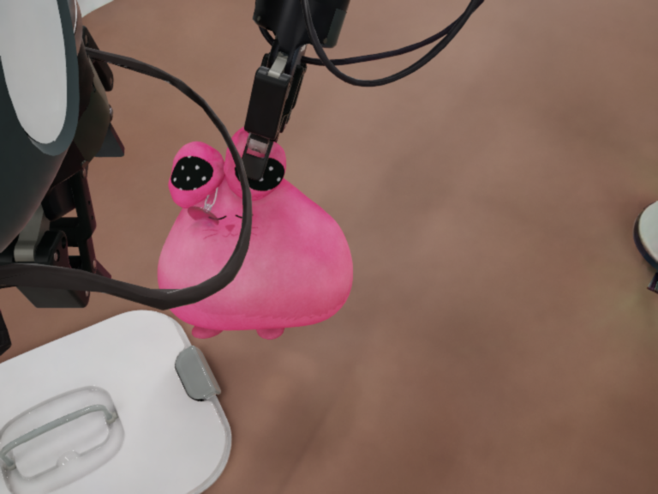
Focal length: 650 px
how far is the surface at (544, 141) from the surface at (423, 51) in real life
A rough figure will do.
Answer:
Around 11 inches.
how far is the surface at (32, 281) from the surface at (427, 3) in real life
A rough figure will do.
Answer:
Around 45 inches.
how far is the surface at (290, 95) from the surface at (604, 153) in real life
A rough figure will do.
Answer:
Around 25 inches.
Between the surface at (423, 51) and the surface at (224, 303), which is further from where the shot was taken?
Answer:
The surface at (423, 51).
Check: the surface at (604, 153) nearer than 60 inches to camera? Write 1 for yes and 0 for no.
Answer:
1
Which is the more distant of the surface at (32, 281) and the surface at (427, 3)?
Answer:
The surface at (427, 3).
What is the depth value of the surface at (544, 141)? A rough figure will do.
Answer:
Around 40 inches.
